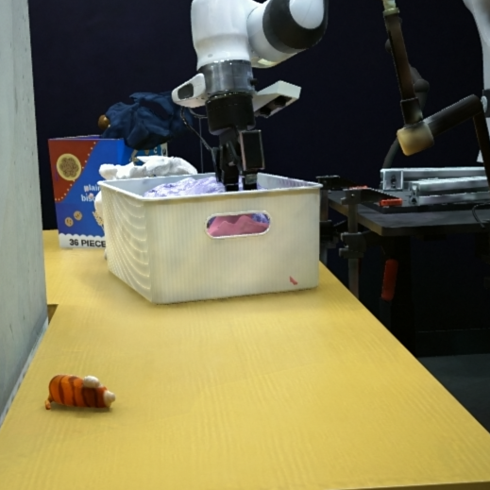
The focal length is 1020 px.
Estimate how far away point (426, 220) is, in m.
1.72
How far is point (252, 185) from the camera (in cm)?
157.5
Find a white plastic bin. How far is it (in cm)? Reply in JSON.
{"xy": [144, 248], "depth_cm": 153.6}
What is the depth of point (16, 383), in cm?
119.0
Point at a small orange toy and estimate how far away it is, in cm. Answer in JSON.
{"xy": [72, 392], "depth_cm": 103.4}
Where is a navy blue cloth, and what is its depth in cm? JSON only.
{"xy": [125, 119], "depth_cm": 210.3}
